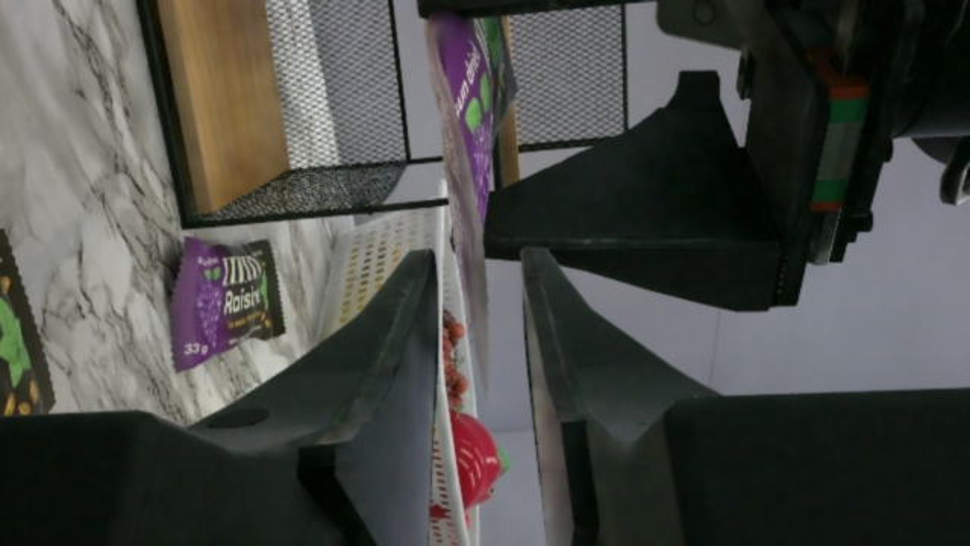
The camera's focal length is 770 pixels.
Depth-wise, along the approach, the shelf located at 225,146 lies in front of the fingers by 19.3 cm.
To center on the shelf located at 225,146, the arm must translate left.
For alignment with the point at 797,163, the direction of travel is right.
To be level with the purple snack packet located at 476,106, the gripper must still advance 1.9 cm.
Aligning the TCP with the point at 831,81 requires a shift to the right.
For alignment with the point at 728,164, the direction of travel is right.
